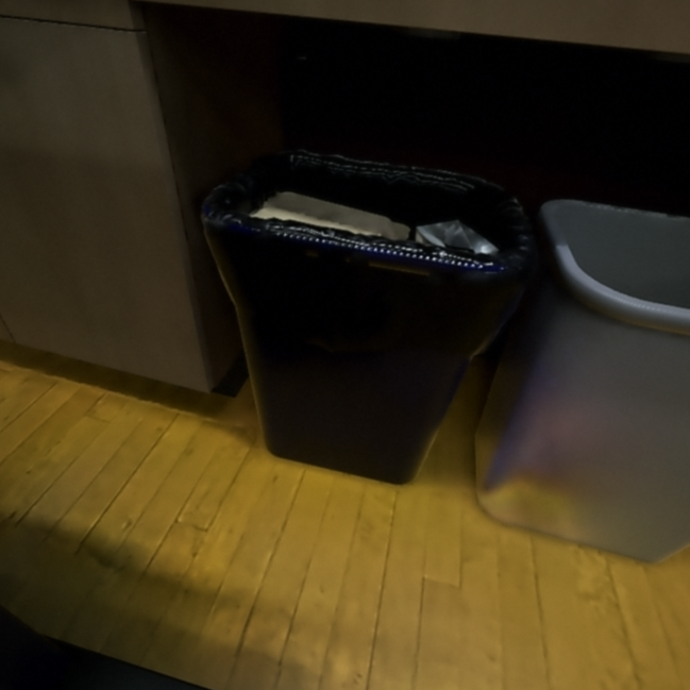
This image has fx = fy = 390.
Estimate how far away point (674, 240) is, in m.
0.566
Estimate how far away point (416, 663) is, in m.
0.523
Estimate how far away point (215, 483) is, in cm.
69.8
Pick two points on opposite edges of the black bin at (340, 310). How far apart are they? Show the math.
Actual span ≈ 54.1 cm
Edge pixels: (334, 470), (380, 163)
Span in the image = sqrt((380 - 334)^2 + (470 - 163)^2) = 310 px
